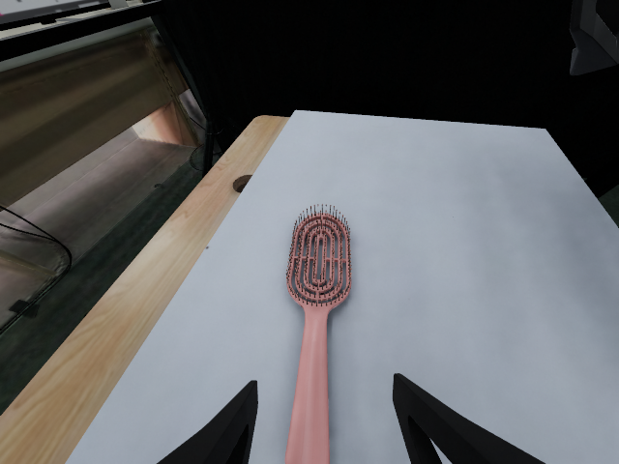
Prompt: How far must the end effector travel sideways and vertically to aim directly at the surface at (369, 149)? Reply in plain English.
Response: Before approaching the surface at (369, 149), the arm must first move 0.103 m right and 0.183 m up.

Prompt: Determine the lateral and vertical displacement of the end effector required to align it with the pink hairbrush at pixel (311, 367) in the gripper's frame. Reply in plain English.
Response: In the gripper frame, pointing the fingers straight at the pink hairbrush at pixel (311, 367) calls for a shift of 0.005 m left and 0.046 m down.

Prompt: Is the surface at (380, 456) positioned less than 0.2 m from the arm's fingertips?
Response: yes

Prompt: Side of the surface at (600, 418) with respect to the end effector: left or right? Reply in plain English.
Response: With respect to the fingers, the surface at (600, 418) is located on the right.

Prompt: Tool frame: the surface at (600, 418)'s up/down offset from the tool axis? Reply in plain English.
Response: Viewed through the wrist-mounted camera, the surface at (600, 418) is displaced vertically from the gripper's boresight by 0.079 m down.

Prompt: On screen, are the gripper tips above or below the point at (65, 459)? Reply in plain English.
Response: In the camera image, the gripper tips are above the point at (65, 459).

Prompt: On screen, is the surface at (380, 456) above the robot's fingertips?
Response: No.

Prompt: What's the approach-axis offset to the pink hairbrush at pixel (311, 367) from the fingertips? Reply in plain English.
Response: Measured along the approach axis, the fingertips are short of the pink hairbrush at pixel (311, 367) by 0.068 m.

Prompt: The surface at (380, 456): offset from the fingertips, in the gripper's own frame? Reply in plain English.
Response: The fingertips will meet the surface at (380, 456) after a gripper-frame move of 0.045 m right, 0.100 m down and 0.047 m forward.

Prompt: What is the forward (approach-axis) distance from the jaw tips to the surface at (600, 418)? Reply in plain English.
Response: Moving straight along its axis, the tool tip reaches the level of the surface at (600, 418) after 0.057 m.

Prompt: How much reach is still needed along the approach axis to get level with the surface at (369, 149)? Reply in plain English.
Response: Projected onto the approach axis, the distance from the fingertips to the surface at (369, 149) comes to 0.317 m.

